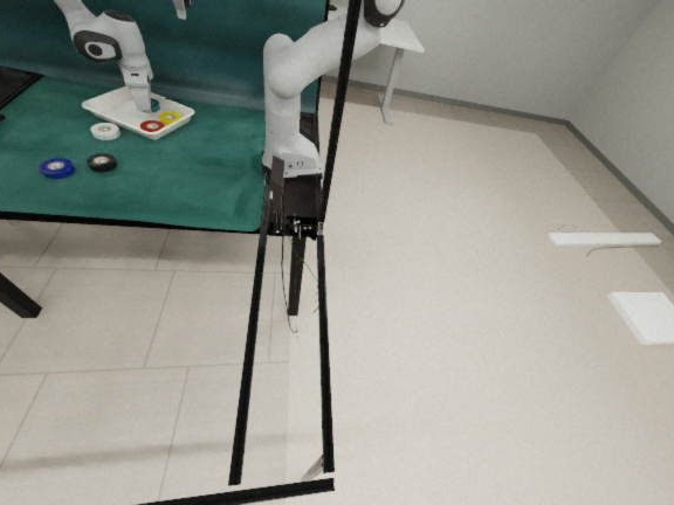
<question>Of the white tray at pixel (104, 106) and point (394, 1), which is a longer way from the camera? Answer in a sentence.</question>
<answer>Between the white tray at pixel (104, 106) and point (394, 1), the one lying at greater depth is the white tray at pixel (104, 106).</answer>
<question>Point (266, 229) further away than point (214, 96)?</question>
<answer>no</answer>
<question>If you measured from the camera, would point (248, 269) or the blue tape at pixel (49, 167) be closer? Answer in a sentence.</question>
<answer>Point (248, 269) and the blue tape at pixel (49, 167) differ in depth, and the closer of them is the blue tape at pixel (49, 167).</answer>
